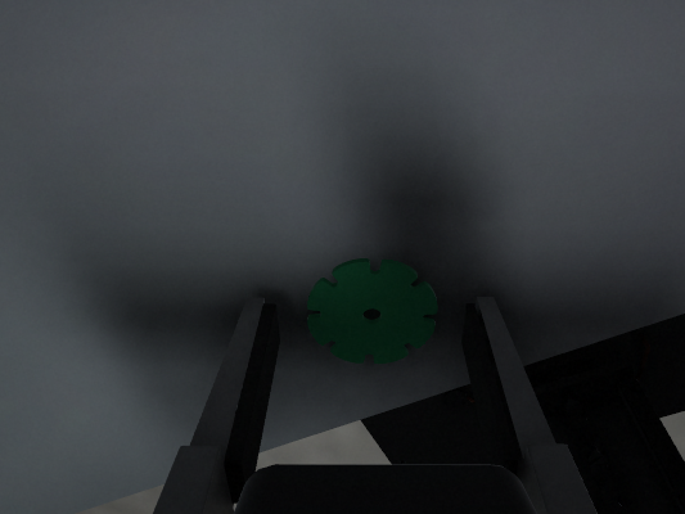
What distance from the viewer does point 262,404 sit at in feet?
0.376

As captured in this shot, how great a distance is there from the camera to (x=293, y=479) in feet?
0.145

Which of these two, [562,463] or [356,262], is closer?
[562,463]

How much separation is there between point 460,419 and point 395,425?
84 millimetres

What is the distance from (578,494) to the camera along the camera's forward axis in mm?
82

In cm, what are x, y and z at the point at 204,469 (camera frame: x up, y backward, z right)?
(-3.4, -8.8, -2.2)

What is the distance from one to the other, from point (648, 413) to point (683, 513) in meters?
0.090

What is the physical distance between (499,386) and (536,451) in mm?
21

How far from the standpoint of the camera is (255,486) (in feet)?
0.143

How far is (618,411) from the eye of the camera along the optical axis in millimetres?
574

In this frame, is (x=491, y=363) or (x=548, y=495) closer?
(x=548, y=495)

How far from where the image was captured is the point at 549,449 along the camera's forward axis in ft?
0.293

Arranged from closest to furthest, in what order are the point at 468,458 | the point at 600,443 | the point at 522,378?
1. the point at 522,378
2. the point at 600,443
3. the point at 468,458

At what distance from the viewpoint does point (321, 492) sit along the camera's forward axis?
42 mm

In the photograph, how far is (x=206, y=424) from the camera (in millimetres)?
101

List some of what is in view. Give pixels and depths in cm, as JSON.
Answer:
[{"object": "green snowflake block", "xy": [397, 276], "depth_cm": 13.2}]

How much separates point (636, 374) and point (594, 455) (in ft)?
0.425

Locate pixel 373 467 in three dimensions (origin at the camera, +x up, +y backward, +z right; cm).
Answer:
(-1.8, -4.6, 0.3)
